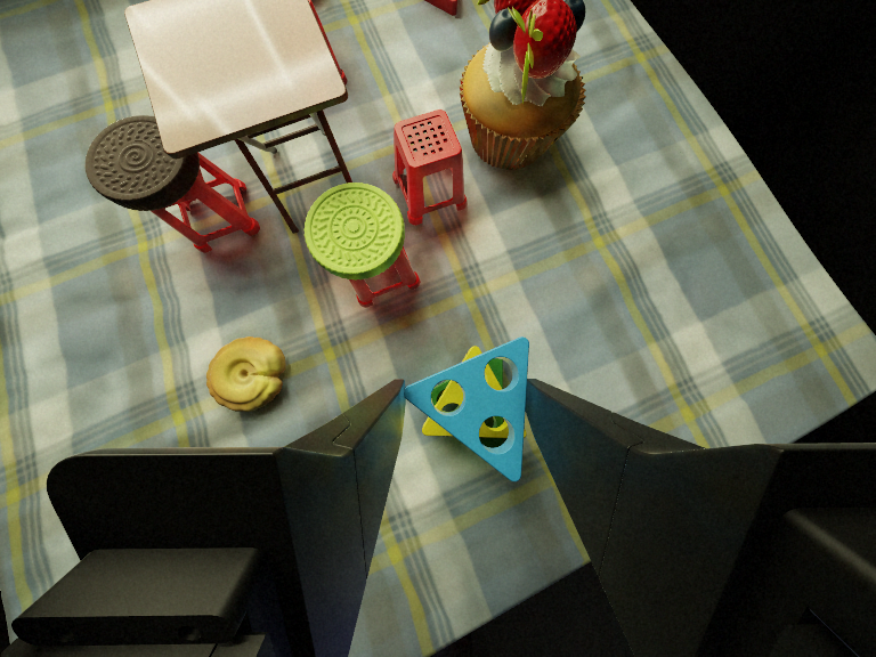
Q: What advance is still needed to bring the fingertips level with the red stool @ (210, 197) (m)?
A: 0.059m
Q: What advance is still needed to bring the fingertips level with the small table @ (240, 71) (m)?
A: 0.033m
Q: What advance is still needed to bring the fingertips level with the light green disc @ (337, 227) (m)?
A: 0.033m
Q: What advance is still needed to bring the fingertips level with the dark brown cookie @ (142, 161) (m)?
A: 0.045m
